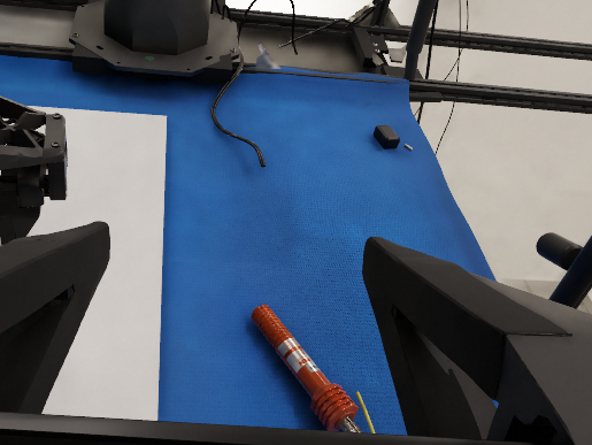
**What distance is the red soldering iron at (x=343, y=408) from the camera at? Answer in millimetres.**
431

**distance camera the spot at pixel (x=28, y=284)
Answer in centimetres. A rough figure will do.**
12

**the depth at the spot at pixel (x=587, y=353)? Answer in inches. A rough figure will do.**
4

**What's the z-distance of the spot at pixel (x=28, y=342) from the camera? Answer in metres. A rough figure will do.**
0.13

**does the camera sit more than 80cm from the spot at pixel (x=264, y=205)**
no

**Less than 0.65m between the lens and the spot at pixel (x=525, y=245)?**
no

